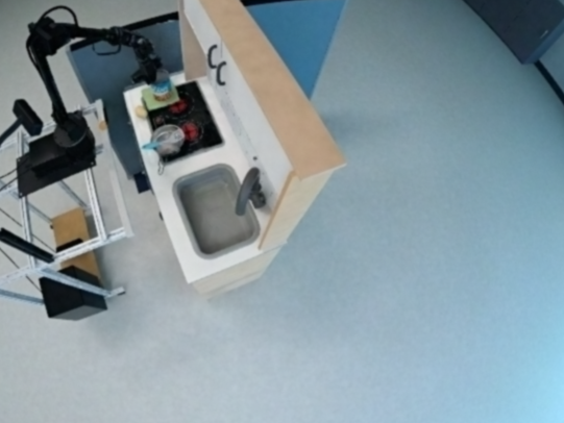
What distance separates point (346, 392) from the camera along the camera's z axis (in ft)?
4.38

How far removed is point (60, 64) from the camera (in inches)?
66.80

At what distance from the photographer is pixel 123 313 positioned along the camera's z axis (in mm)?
1289

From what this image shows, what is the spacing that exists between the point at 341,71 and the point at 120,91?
1534mm

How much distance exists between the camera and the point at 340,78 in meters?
2.00

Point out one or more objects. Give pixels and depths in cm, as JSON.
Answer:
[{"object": "silver metal pot", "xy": [167, 147], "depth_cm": 86.2}, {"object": "green cloth", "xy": [147, 98], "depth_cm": 90.0}]

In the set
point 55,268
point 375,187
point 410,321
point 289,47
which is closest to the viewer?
point 289,47

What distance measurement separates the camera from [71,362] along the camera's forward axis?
1152mm

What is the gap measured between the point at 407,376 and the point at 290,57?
63.86 inches

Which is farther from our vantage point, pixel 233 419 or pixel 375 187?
pixel 375 187

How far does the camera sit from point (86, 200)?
143.1 centimetres

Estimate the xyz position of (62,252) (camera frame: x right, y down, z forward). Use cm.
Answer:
(-56.5, 11.0, 68.5)

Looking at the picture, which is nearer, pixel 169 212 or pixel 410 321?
pixel 169 212

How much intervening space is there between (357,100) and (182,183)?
1.48m

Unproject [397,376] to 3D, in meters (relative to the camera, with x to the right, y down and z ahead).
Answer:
(0.584, 0.831, 1.394)

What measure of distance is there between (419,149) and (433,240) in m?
0.60

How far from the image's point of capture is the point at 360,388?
1349mm

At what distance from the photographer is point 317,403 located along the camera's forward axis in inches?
50.99
